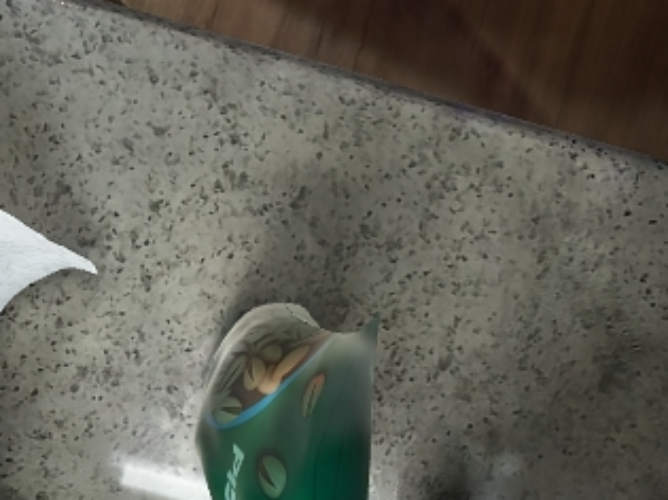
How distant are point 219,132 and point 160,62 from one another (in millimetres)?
46

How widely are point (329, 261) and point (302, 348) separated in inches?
4.49

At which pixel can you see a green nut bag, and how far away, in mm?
(306, 441), 307 mm

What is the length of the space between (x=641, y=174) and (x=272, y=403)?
0.797 ft

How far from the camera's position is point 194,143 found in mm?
440

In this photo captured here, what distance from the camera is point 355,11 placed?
1.29 metres

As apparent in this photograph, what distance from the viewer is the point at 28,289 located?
440 mm

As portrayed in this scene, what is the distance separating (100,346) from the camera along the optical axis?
0.45m

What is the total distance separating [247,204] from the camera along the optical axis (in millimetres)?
447

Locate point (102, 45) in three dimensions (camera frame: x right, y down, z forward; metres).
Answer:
(-0.116, -0.103, 0.429)

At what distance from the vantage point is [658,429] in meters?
0.48

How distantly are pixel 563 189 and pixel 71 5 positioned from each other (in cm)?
26.7

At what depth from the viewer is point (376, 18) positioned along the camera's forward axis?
129.6cm

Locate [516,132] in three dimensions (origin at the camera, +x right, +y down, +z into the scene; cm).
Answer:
(9.2, -6.0, 45.8)

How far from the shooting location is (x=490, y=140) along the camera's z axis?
0.46m
